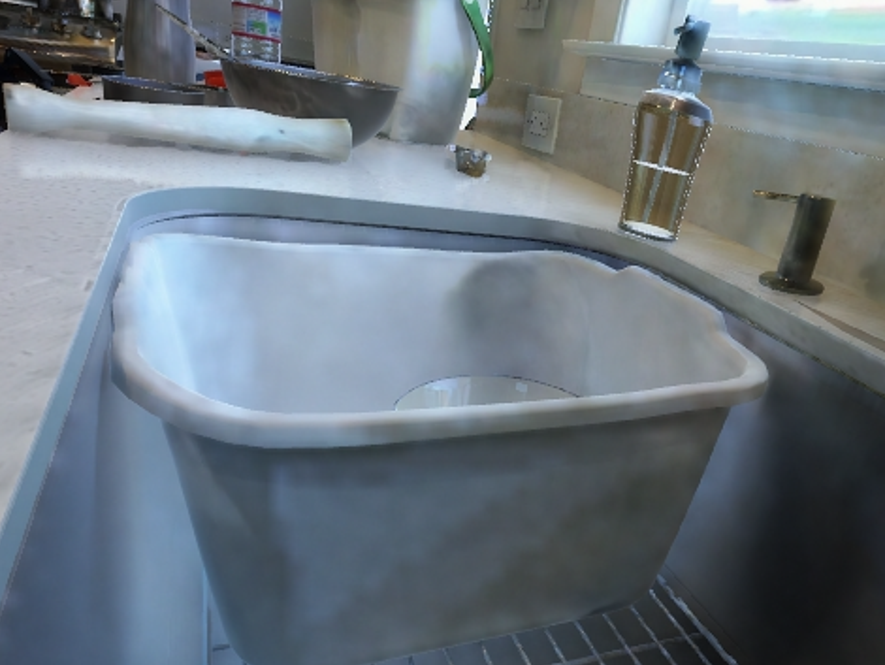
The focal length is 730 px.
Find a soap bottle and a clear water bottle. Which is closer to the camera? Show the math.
Soap bottle: at (652, 213), depth ≈ 64.3 cm
Clear water bottle: at (258, 10), depth ≈ 95.2 cm
Comparison: 64.3 < 95.2
Answer: soap bottle
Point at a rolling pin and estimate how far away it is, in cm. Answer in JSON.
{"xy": [149, 121], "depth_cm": 63.5}
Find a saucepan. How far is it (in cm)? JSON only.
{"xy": [85, 0], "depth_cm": 222.6}
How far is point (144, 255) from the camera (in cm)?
42.4
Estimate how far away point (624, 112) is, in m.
0.922
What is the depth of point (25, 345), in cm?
25.0
